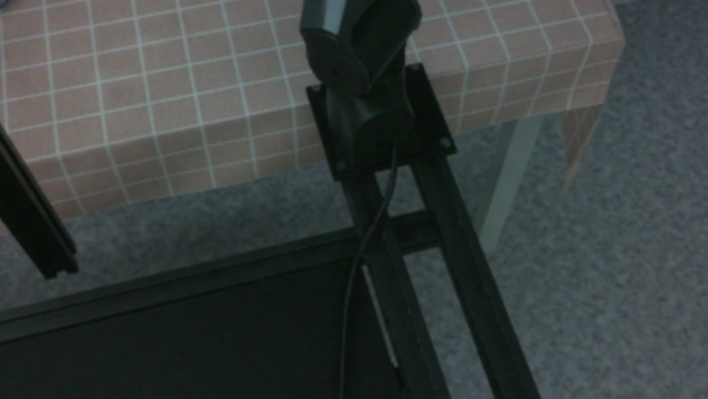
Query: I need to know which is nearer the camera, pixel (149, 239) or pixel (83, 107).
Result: pixel (83, 107)
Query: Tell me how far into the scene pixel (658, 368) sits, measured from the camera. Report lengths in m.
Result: 1.49 m
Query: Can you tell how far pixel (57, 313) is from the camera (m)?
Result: 0.76 m
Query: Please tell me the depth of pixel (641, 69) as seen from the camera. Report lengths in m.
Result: 1.82 m
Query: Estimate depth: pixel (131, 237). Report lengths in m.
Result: 1.60 m
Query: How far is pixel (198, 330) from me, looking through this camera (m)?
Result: 0.74 m
